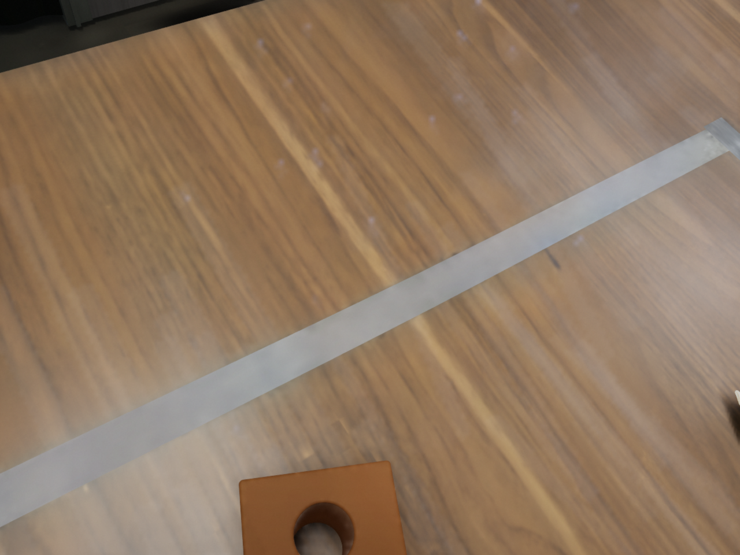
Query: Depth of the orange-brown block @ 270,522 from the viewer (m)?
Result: 0.216 metres, roughly.
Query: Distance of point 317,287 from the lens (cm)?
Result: 30.9 centimetres from the camera.
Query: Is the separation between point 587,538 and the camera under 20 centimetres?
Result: no
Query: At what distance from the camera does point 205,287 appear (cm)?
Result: Around 30.1 centimetres.
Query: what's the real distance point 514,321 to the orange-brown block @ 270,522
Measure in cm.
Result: Around 15.4 centimetres, point to point.
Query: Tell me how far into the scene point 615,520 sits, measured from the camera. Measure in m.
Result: I'd estimate 0.273 metres.
